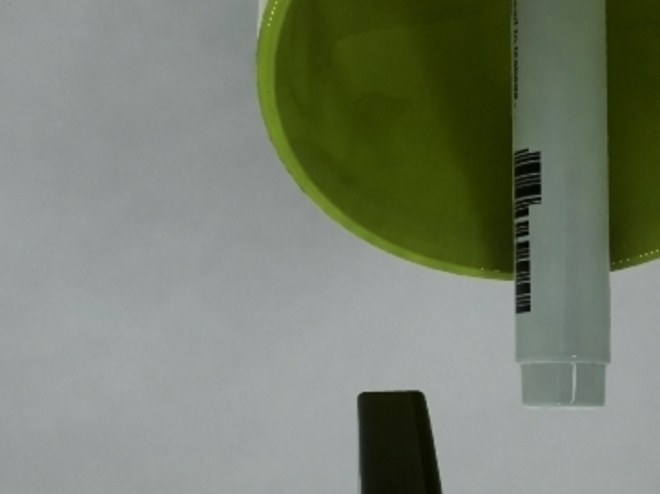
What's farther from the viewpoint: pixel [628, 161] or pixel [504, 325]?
pixel [504, 325]

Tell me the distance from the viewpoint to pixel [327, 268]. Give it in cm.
38.8 centimetres

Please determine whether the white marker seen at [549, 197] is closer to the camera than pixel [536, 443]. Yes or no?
yes

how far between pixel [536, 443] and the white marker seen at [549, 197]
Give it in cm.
21.7 centimetres

